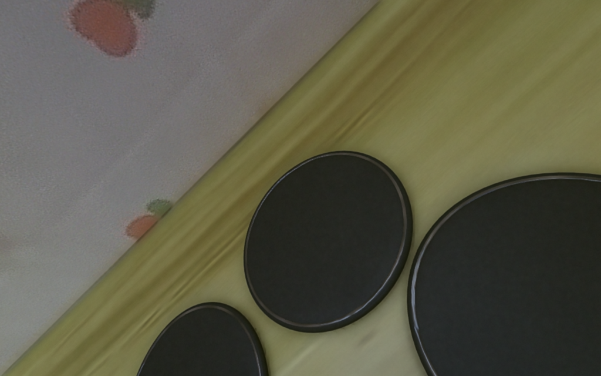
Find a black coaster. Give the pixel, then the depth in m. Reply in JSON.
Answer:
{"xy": [300, 278], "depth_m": 0.181}

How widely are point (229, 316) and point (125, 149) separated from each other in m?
0.152

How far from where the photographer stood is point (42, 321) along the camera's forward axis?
30.7 cm

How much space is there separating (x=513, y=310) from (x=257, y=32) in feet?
0.772

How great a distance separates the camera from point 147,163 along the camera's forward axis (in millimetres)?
266

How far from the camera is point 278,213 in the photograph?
0.213 metres

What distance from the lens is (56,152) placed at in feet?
0.747

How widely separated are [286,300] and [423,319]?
0.073 metres

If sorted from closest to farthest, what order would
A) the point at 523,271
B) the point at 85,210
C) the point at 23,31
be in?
the point at 523,271 → the point at 23,31 → the point at 85,210

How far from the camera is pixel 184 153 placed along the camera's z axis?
275 millimetres

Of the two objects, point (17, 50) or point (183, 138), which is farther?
point (183, 138)

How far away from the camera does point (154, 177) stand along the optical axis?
0.903ft

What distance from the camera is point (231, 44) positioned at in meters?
0.242

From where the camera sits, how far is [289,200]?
0.701ft

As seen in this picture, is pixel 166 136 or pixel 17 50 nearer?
pixel 17 50

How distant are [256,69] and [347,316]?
0.198 meters

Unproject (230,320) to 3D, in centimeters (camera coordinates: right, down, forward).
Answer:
(-4.2, 7.9, 19.4)

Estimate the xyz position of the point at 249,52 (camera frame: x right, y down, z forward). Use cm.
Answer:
(-3.9, -10.5, 25.2)
